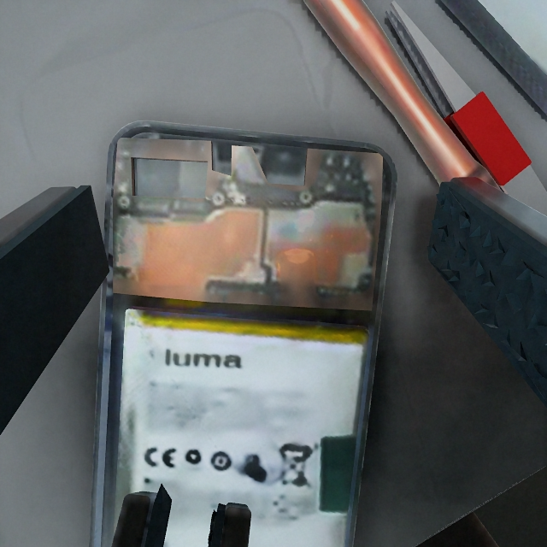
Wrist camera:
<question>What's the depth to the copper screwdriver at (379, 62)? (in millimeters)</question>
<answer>101 millimeters.</answer>
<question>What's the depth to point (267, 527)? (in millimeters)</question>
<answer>116 millimeters.</answer>
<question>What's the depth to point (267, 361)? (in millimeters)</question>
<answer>111 millimeters.</answer>
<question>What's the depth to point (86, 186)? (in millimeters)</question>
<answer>87 millimeters.</answer>
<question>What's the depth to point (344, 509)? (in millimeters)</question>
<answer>116 millimeters.</answer>
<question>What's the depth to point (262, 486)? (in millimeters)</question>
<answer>115 millimeters.</answer>
